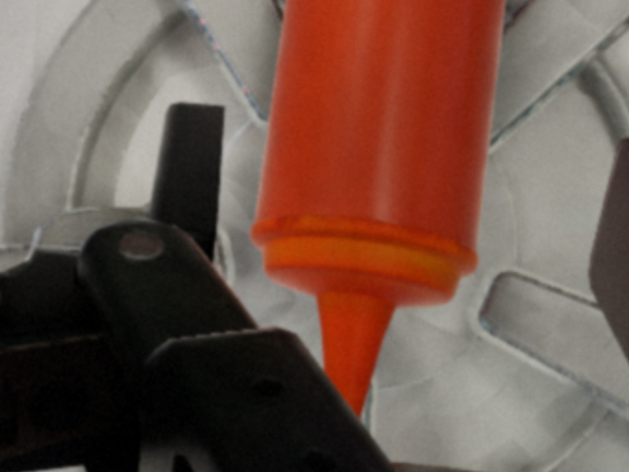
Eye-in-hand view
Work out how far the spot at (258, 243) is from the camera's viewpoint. Approx. 19.8 cm
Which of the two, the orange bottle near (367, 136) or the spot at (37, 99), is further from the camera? The spot at (37, 99)
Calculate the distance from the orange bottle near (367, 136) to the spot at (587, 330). Approx. 5.7 cm
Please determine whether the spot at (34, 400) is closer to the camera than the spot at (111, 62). Yes
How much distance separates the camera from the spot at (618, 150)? Approx. 16.8 cm
